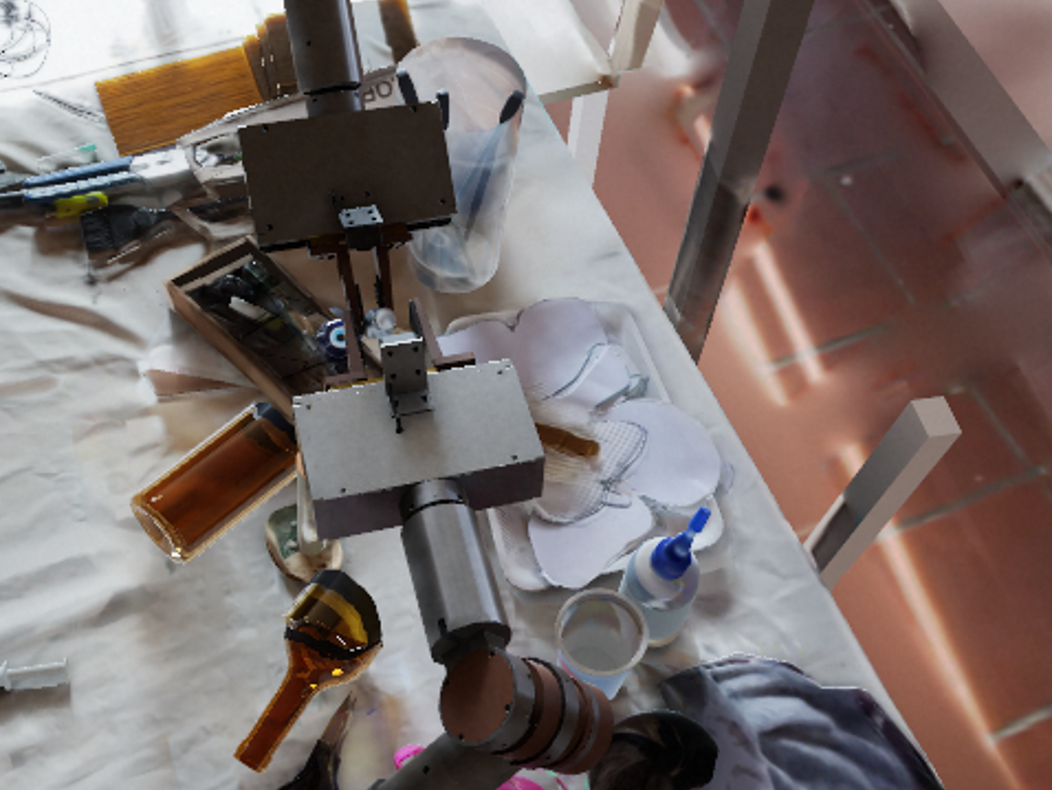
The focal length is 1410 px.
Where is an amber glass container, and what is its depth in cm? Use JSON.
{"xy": [247, 472], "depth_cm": 119.9}
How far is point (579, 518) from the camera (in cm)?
126.0
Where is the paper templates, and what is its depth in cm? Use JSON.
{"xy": [571, 511], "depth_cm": 126.0}
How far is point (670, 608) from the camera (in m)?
1.149
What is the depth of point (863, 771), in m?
1.157
